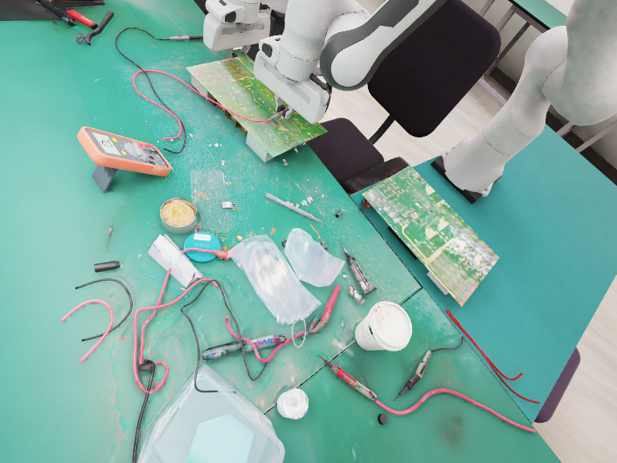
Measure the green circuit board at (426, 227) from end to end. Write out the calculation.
Physical span: about 32.9 cm
Edge pixels: (382, 181), (479, 283)
Span in the image = sqrt((479 - 382)^2 + (283 - 181)^2) = 141 px
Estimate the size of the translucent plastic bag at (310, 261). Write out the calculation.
Physical span: about 12.2 cm
Edge pixels: (286, 243), (334, 279)
Span in the image = sqrt((334 - 286)^2 + (279 - 243)^2) = 60 px
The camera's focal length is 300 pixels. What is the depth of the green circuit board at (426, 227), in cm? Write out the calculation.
Depth = focal length * physical span / span in the image = 300 * 32.9 / 141 = 70.0 cm
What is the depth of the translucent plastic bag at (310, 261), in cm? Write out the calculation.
Depth = focal length * physical span / span in the image = 300 * 12.2 / 60 = 61.0 cm
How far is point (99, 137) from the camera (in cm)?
51.3
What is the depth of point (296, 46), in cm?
58.0
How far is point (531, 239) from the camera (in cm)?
88.7
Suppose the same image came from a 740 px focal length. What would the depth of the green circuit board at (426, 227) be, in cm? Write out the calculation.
Depth = focal length * physical span / span in the image = 740 * 32.9 / 141 = 172.7 cm
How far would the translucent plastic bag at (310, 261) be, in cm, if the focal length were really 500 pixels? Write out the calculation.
Depth = focal length * physical span / span in the image = 500 * 12.2 / 60 = 101.7 cm
